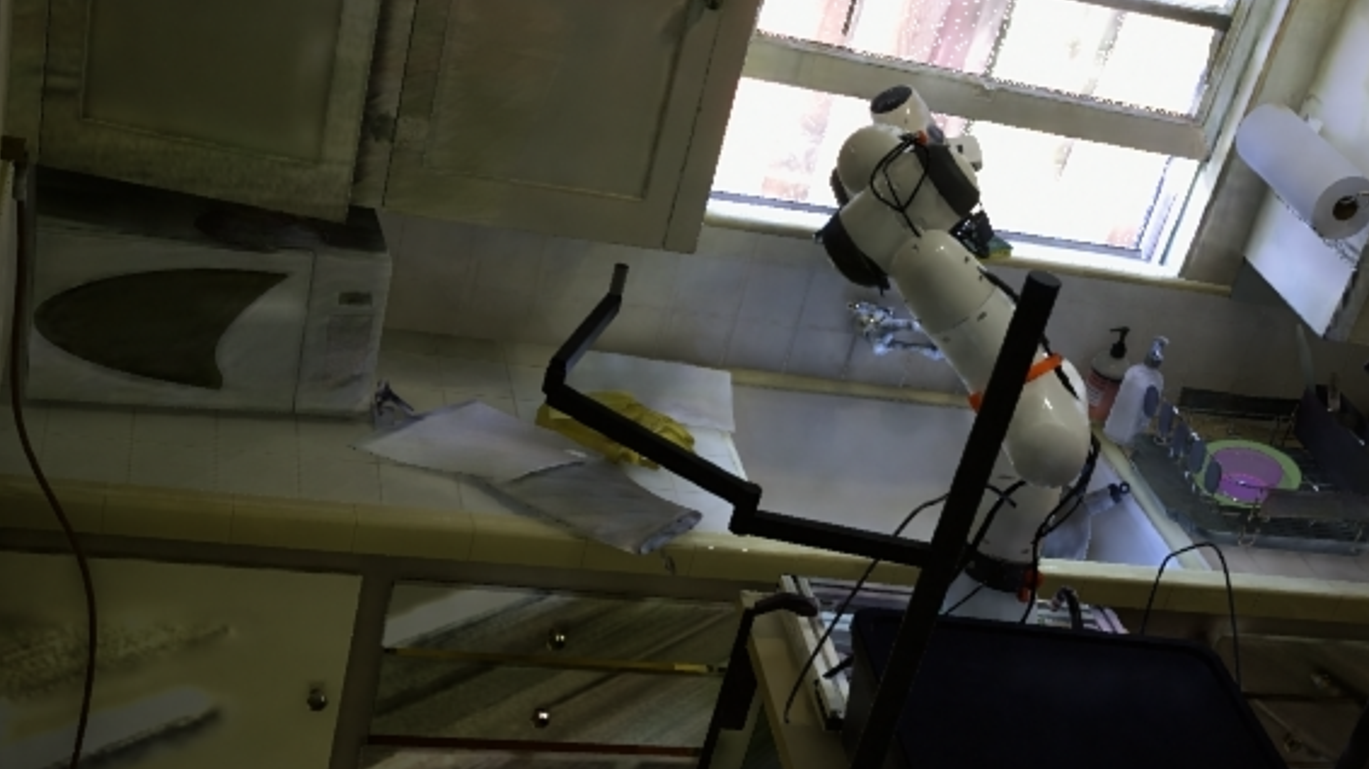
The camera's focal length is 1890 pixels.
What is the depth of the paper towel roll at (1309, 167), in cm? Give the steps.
Physical span ≈ 10.9 cm
Edges: (1281, 195), (1332, 145)
Span in pixels = √((1332 - 1281)² + (195 - 145)²) = 71 px
Distance = focal length × physical span / span in pixels = 1890 × 10.9 / 71 = 290.2 cm
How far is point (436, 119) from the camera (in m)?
2.501
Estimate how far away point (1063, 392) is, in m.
2.385
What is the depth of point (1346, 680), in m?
3.184
